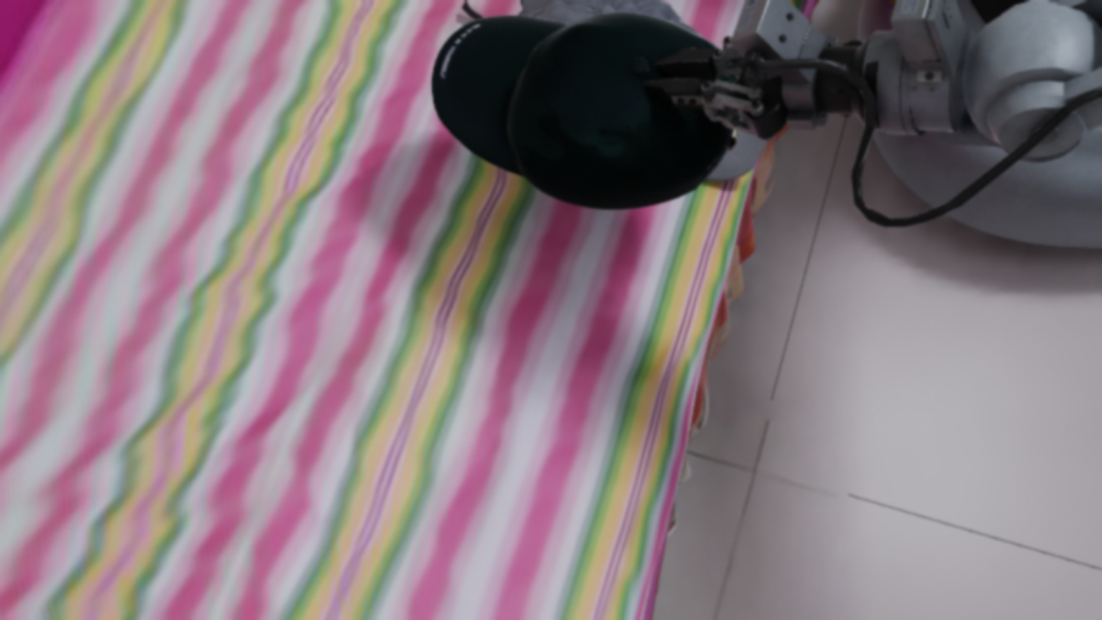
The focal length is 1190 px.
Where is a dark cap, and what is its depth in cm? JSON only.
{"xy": [590, 155], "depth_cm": 95.0}
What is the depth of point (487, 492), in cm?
106.5
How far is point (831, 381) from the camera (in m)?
1.649
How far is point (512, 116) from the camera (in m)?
1.006
